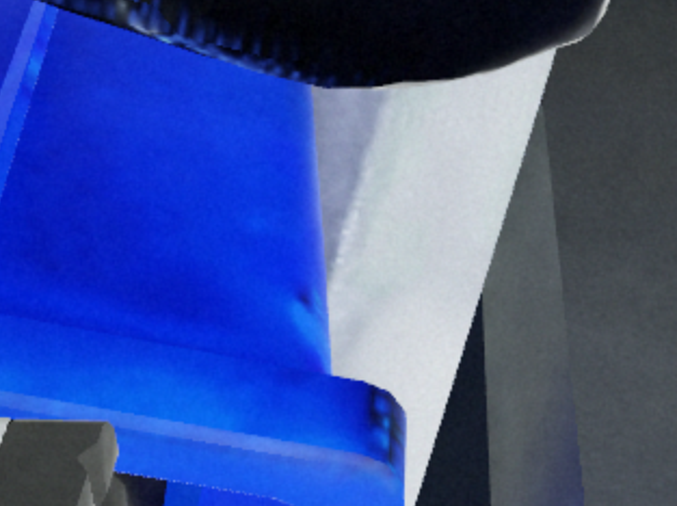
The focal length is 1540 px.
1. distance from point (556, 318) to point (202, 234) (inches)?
Around 13.8 in.
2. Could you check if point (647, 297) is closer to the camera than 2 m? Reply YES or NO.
YES
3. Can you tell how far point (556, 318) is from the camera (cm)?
Around 69.6 cm.
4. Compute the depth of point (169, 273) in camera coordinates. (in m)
Approximately 0.355 m.
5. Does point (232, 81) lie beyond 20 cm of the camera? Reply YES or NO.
YES
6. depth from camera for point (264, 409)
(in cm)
29.8 cm or so.
